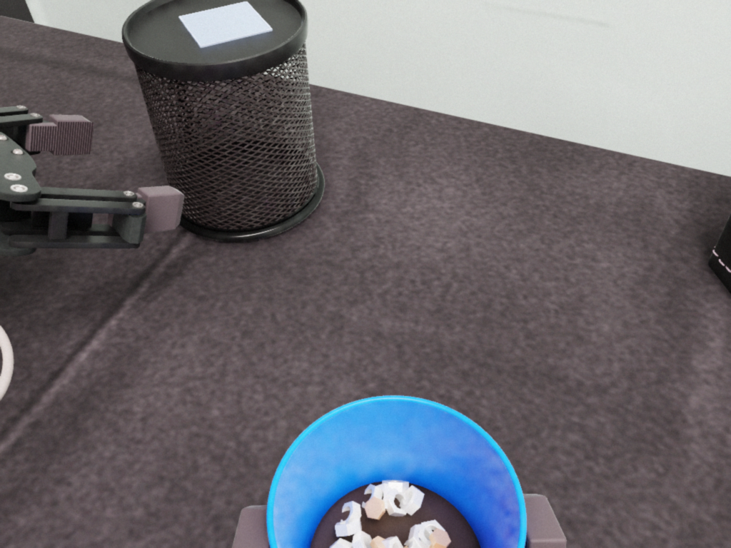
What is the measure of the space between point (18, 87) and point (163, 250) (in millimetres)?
217

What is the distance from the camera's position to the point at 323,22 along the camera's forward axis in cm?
75.1

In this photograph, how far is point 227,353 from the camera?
1.001 ft

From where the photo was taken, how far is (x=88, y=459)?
10.60 inches

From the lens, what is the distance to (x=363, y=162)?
405 mm

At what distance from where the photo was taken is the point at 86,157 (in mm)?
414

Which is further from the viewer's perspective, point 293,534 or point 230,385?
point 230,385

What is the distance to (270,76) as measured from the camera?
47.9cm

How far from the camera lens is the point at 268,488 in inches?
10.19

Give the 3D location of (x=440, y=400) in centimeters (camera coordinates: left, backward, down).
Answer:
(-3.1, -28.5, 5.3)

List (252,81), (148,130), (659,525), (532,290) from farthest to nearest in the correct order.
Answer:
1. (148,130)
2. (532,290)
3. (252,81)
4. (659,525)

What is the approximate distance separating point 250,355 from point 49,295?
0.358ft

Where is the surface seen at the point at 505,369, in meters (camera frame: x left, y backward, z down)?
(-0.060, -0.296, 0.041)

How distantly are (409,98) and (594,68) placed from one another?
8.03 inches

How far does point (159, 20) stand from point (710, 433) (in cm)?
30.3

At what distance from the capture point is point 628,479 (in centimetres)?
25.8

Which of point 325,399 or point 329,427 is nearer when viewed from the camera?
point 329,427
